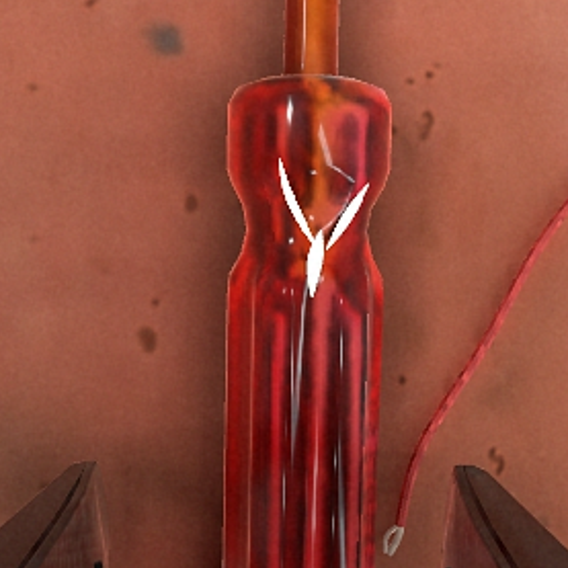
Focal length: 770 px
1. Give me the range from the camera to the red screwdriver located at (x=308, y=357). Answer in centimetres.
9.4
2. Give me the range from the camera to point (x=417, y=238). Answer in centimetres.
11.6
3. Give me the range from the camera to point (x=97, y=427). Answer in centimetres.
10.9
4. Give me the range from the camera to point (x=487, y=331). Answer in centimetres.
11.7
